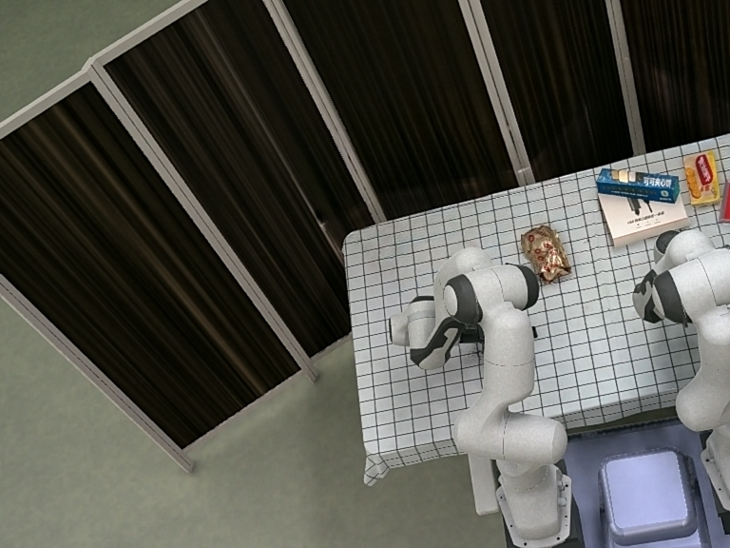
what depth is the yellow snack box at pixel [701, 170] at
3.57 m
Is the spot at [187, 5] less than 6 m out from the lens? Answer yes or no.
yes
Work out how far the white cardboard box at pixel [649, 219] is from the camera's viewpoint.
3.51 m
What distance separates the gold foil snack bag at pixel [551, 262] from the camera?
3.54 m
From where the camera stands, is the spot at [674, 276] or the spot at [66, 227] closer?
the spot at [674, 276]
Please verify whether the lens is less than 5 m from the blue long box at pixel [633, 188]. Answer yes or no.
yes
